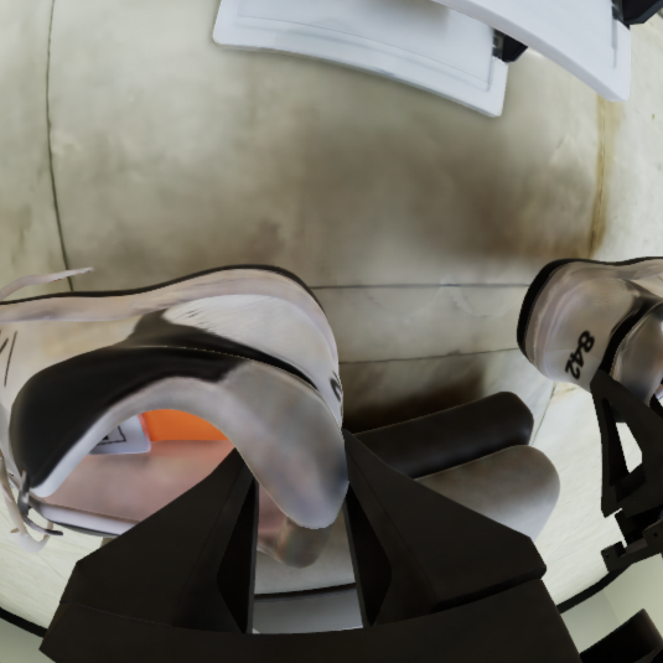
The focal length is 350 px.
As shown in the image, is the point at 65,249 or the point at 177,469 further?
the point at 65,249

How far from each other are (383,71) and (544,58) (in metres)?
0.202

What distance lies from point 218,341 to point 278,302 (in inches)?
1.55

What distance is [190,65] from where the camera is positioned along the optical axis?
21.4cm

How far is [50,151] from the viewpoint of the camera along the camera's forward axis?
219 mm

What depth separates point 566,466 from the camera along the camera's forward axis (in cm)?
55.9

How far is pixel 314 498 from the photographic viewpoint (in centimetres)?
7.0

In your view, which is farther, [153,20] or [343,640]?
[153,20]

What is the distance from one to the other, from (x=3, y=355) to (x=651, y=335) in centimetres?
32.1

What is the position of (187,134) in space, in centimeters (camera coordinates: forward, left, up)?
(24.2, 11.9, 16.7)

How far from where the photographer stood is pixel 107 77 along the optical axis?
0.660ft

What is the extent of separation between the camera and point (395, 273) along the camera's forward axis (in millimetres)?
327

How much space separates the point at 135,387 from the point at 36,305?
118 millimetres

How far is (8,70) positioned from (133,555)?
436mm

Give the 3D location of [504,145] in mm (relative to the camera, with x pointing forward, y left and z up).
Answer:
(282, -178, 179)

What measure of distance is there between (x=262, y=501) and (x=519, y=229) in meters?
0.350

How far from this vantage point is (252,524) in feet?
0.290

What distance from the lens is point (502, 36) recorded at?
0.714 feet

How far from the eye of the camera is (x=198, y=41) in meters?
0.204

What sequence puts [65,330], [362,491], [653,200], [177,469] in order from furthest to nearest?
[653,200], [177,469], [65,330], [362,491]

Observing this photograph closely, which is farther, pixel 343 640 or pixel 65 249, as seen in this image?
pixel 65 249

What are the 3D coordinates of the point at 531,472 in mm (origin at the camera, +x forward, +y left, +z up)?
(260, -181, -127)

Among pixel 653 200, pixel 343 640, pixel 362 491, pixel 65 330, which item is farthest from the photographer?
pixel 653 200
